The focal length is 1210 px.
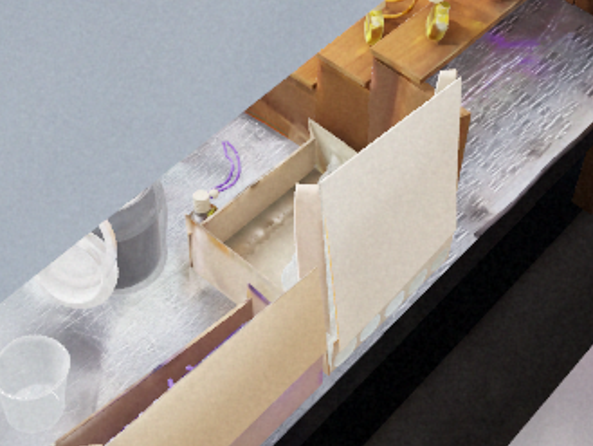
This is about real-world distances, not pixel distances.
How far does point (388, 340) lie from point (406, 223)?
0.658 ft

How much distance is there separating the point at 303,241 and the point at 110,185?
0.42 m

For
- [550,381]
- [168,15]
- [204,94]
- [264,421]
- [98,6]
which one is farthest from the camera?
[550,381]

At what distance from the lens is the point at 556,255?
185.6cm

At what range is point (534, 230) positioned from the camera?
6.180 ft

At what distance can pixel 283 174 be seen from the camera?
1397 mm

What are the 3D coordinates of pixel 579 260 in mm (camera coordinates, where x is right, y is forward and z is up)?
(435, 1850, -58)

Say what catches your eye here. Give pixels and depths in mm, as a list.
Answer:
- clear plastic cup [17,376]: 1234 mm
- yellow bottle [438,22]: 1257 mm

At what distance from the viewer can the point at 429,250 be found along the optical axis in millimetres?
1285

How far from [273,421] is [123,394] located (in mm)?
151

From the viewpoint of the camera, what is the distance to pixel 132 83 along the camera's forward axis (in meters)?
0.70

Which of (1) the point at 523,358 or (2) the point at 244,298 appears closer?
(2) the point at 244,298

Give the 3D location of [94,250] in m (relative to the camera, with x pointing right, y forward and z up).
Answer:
(-0.201, 1.212, -0.027)

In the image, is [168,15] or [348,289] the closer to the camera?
[168,15]

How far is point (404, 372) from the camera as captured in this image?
5.622 ft

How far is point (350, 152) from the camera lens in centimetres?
137.2

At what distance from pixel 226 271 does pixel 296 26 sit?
53.4 centimetres

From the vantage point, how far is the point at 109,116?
2.279 ft
